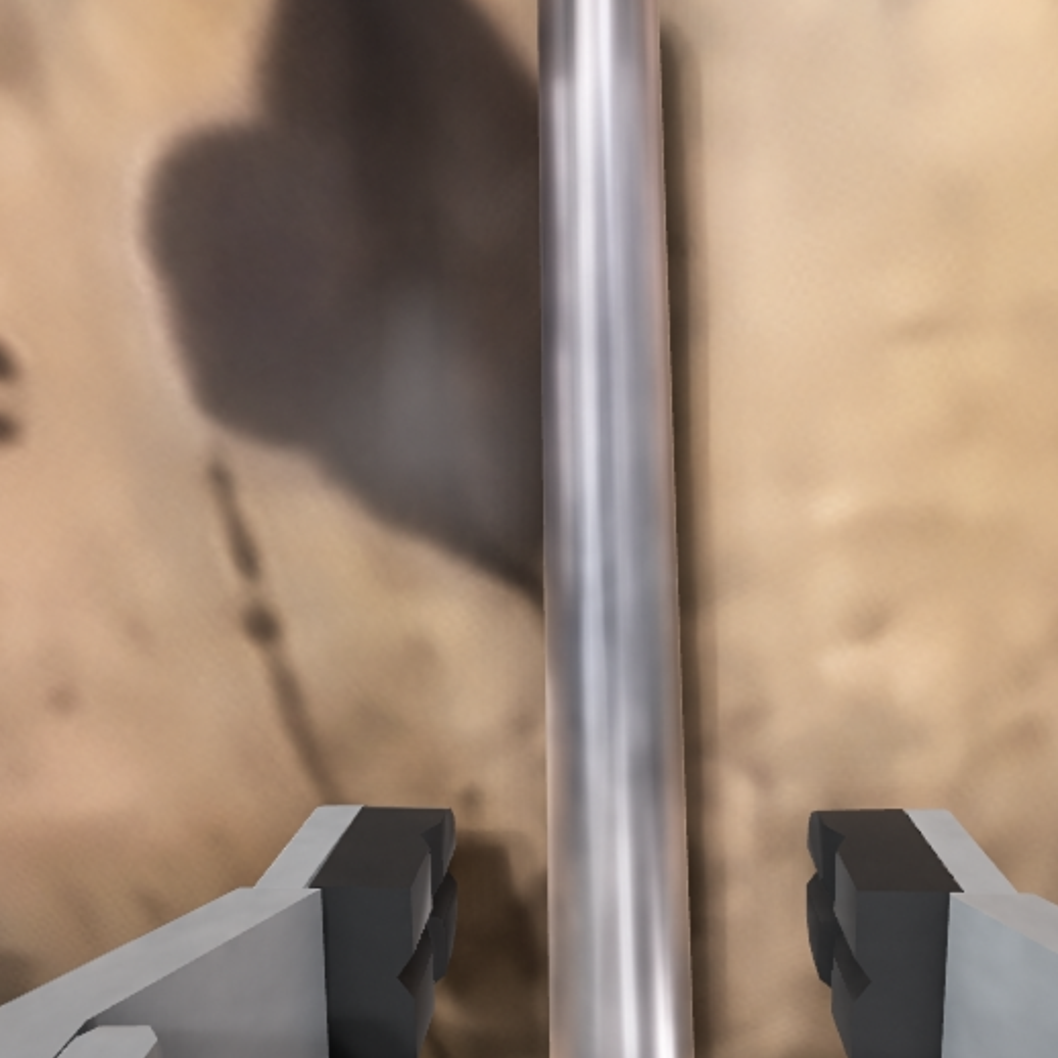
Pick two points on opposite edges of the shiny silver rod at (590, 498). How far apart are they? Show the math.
Physical size ≈ 1.4 cm
Edges: (543, 499), (675, 497)
Size in pixels = √((675 − 543)² + (499 − 497)²) = 132 px
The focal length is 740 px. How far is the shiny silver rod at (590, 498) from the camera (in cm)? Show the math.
Depth = focal length × physical size ÷ size in pixels = 740 × 1.4 ÷ 132 = 7.8 cm
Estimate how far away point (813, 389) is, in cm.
8.3
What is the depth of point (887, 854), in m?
0.072
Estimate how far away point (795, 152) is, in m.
0.079
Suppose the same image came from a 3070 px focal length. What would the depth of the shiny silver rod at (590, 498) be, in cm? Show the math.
Depth = focal length × physical size ÷ size in pixels = 3070 × 1.4 ÷ 132 = 32.6 cm
